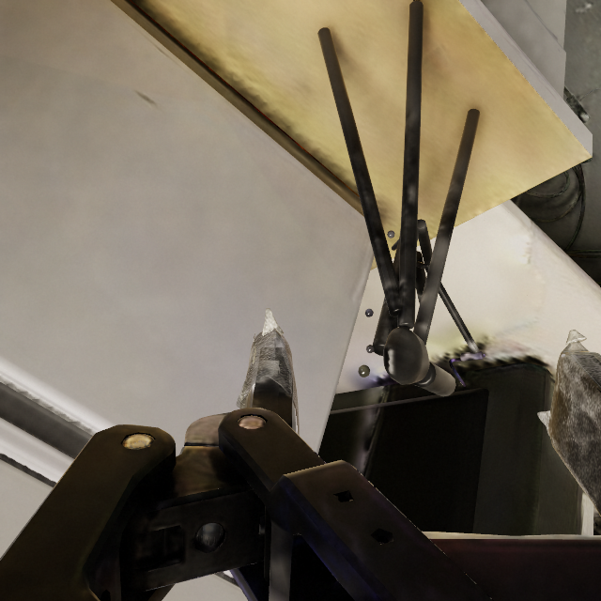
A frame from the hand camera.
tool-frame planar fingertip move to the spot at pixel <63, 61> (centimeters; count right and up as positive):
[-17, +7]
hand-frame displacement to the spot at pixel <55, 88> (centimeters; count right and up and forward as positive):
[-17, +6, +29]
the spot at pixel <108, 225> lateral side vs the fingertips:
left
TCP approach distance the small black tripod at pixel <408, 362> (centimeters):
20
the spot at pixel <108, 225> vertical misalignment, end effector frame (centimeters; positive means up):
-2
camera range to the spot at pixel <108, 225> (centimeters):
42
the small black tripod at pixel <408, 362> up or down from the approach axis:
down
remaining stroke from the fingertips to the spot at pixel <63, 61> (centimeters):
31
